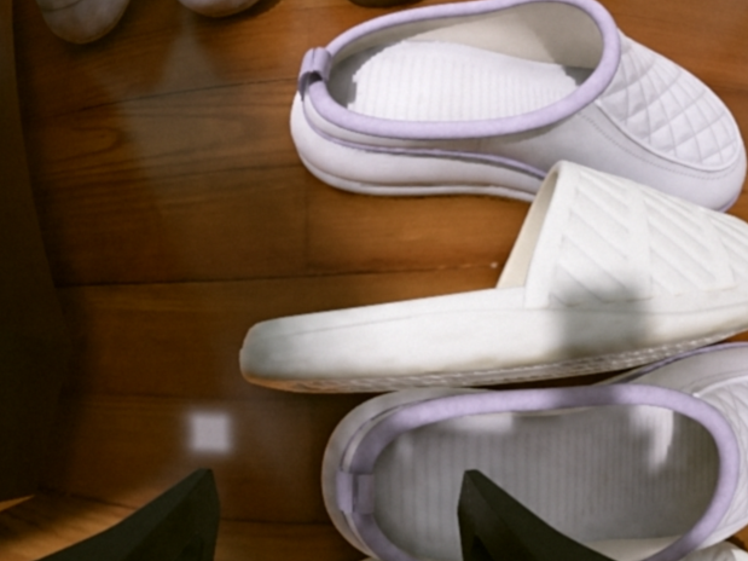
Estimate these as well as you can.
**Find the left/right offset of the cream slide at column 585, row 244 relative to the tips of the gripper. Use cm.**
8.5 cm to the right.

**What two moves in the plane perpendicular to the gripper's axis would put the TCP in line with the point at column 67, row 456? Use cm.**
16.7 cm to the left and 10.4 cm down.

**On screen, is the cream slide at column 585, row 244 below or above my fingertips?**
Above.

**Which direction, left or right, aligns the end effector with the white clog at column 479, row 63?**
Right.

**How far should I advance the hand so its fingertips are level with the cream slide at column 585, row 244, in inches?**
2.7 in.

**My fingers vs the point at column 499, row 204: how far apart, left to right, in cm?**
8.8 cm to the right.

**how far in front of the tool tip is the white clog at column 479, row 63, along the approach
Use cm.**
17.7 cm.

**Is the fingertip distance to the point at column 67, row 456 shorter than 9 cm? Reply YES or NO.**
NO.

